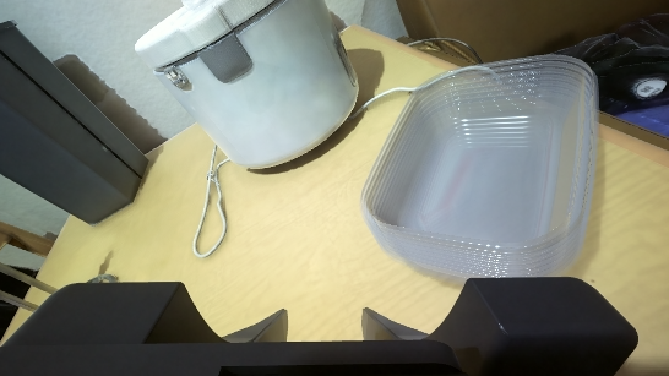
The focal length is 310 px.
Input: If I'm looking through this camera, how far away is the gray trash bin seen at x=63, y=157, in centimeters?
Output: It's about 56.7 cm away.
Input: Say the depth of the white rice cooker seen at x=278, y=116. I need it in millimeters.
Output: 417 mm, roughly.
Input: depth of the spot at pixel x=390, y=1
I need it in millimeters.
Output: The camera is 866 mm from the spot at pixel x=390, y=1.
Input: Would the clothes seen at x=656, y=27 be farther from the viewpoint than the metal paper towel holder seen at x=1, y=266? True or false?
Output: True.
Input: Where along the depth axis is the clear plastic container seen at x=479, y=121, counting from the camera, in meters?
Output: 0.328 m or so.
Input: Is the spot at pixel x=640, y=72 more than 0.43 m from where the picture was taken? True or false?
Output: True.
